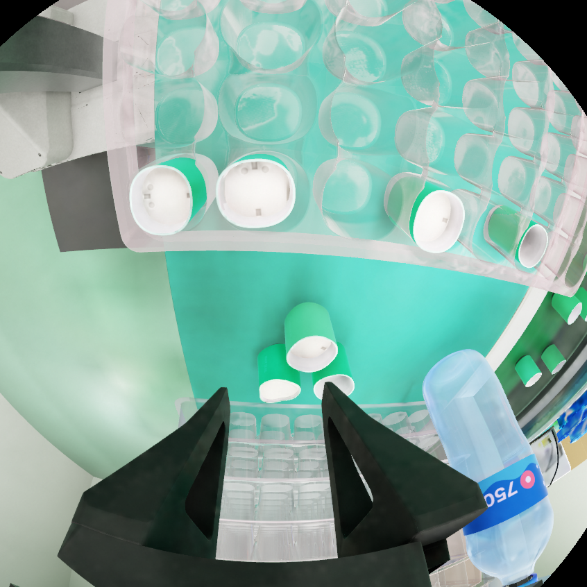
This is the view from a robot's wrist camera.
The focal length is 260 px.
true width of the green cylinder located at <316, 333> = 3.0 cm
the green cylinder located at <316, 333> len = 4.4 cm
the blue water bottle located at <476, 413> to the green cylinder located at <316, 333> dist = 14.7 cm
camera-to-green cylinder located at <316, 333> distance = 14.2 cm
